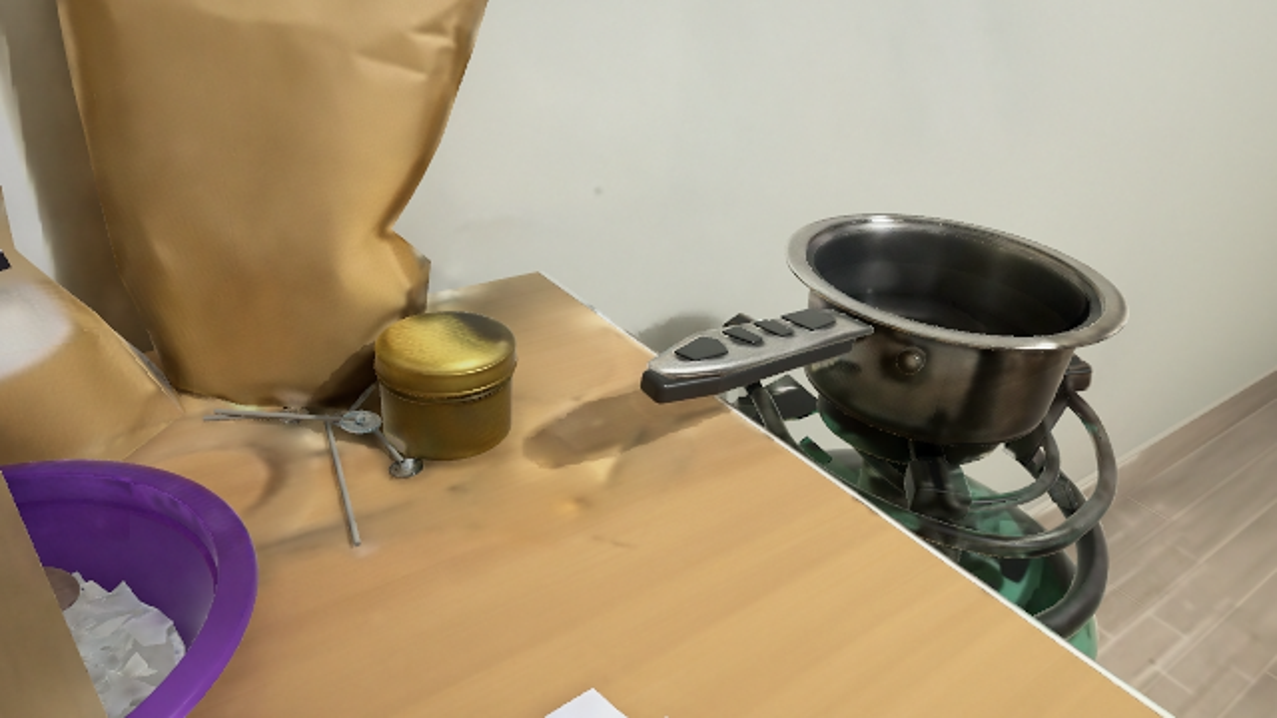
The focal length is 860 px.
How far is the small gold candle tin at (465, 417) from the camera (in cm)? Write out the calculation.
Actual size ≈ 6.3 cm
Opposite edges: (383, 419), (512, 417)
Apparent size = √((512 - 383)² + (419 - 417)²) = 129 px
Distance = focal length · actual size / apparent size = 860 · 6.3 / 129 = 42.0 cm
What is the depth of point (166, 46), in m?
0.371
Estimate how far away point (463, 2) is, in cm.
38.8
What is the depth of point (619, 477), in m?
0.418
